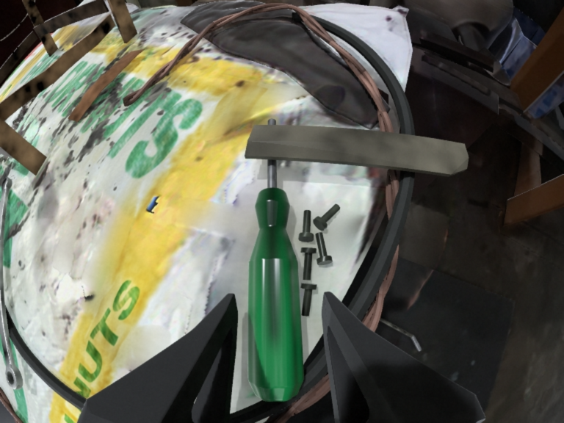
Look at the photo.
distance camera to the flat reddish-brown strip near (100, 81) (centimeters) ... 16.9
front-most of the green handled screwdriver near (275, 360), the brown twisted wire near (382, 115) ... green handled screwdriver
the black cable near (383, 250) distance from viewpoint (centimeters) ... 12.1
